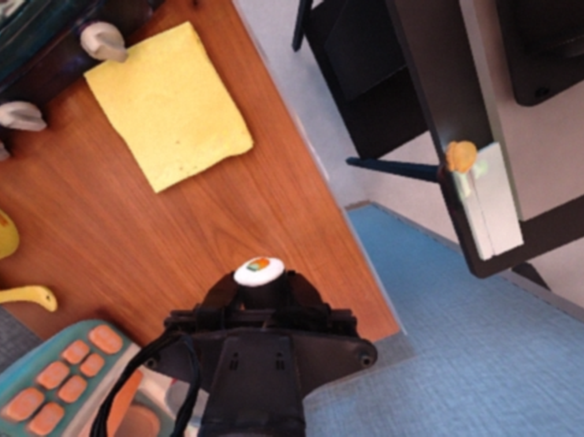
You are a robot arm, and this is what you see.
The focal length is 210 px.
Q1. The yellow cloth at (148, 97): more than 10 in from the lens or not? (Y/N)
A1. N.

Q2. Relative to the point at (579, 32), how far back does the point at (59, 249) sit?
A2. 2.3 in.

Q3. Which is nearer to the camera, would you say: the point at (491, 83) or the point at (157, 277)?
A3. The point at (491, 83).

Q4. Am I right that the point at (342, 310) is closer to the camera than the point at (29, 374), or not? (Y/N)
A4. Y.

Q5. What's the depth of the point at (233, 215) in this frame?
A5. 8.0 in.

